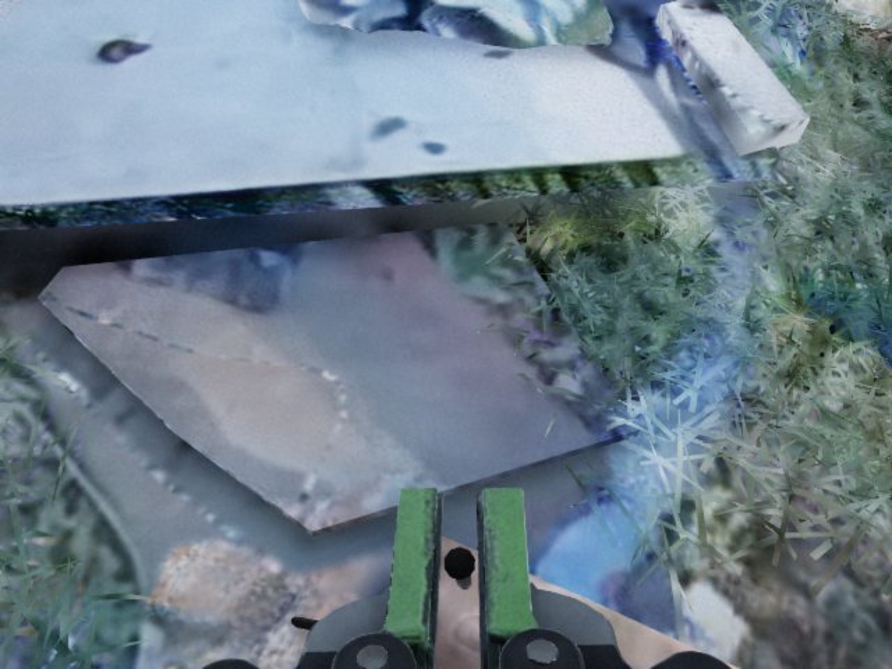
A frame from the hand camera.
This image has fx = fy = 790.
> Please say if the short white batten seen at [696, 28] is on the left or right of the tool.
right
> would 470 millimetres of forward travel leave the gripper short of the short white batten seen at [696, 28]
no
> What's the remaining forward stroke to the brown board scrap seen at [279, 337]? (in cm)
14.5
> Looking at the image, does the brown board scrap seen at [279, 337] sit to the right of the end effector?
no
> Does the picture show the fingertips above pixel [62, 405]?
no
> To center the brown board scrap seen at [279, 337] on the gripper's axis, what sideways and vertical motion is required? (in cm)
left by 6.8, down by 2.1
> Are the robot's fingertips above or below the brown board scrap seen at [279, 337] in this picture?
below
